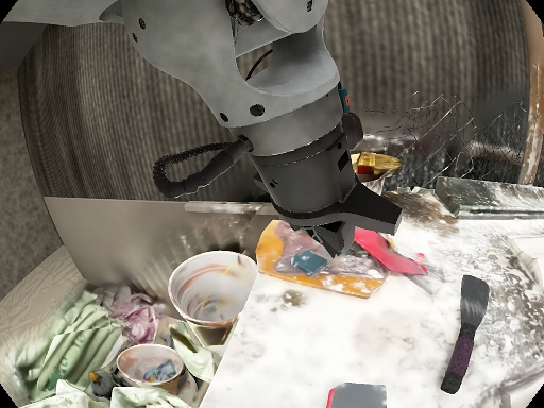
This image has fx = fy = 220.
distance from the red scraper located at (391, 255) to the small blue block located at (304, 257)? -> around 11.6cm
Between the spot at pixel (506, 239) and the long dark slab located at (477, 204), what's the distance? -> around 10.0cm
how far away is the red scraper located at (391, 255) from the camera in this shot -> around 25.9cm
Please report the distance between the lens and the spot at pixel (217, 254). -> around 64.6cm
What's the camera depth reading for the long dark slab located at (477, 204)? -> around 31.7cm
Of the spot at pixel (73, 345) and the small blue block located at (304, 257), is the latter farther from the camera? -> no
